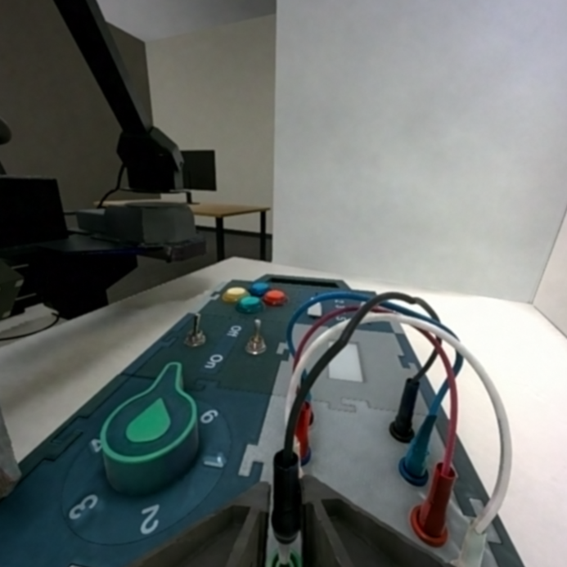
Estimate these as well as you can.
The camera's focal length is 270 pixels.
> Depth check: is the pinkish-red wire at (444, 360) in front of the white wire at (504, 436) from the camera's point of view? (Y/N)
N
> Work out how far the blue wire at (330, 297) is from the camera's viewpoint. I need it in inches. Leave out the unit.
4.7
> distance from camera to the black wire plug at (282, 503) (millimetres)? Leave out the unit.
77
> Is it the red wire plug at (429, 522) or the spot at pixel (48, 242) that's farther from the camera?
spot at pixel (48, 242)
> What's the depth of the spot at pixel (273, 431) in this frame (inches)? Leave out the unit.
6.2
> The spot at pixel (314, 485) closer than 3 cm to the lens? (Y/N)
N
